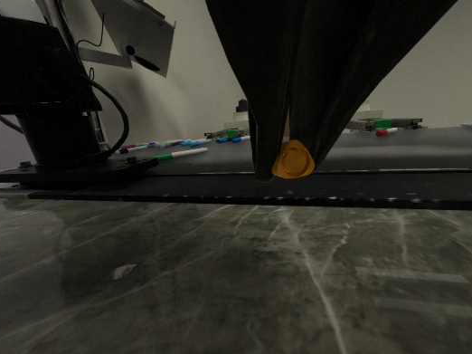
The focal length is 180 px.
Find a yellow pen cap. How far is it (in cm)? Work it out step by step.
Position in the image: (285, 167)
Endpoints: (278, 154), (313, 168)
Span in pixels = sqrt((313 - 278)^2 + (168 - 154)^2) = 38 px
Real span: about 1.2 cm
Distance = focal length * real span / span in pixels = 180 * 1.2 / 38 = 5.7 cm
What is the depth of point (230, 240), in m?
0.101
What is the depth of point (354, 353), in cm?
5.0
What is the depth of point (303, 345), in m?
0.052
